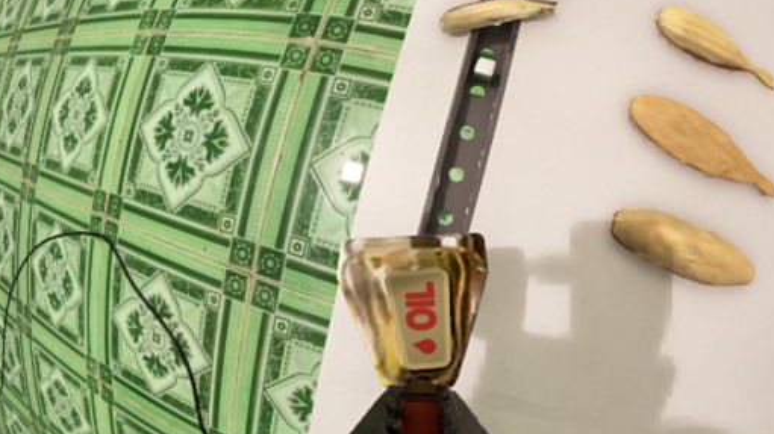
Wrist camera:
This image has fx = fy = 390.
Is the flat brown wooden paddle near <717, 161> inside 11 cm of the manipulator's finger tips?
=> No
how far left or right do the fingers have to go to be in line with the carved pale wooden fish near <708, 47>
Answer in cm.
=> Right by 15.2 cm
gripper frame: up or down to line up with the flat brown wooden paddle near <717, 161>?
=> Up
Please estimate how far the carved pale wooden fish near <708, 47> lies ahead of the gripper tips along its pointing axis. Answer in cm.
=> Approx. 10.6 cm
